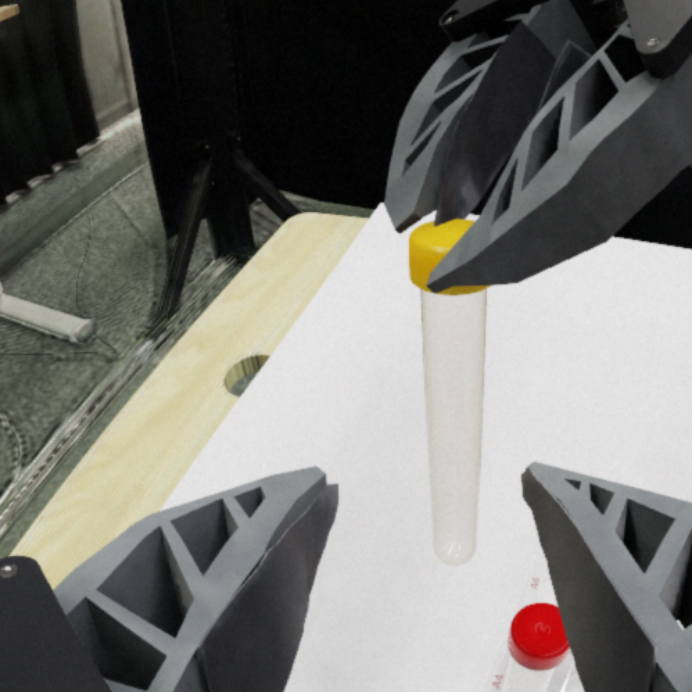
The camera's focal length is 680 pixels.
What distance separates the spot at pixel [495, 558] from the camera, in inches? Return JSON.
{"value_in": 14.0}
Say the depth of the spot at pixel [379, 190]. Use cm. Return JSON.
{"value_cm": 164.5}
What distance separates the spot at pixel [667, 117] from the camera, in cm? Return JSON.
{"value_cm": 12.1}
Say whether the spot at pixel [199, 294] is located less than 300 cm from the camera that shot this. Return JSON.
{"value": true}
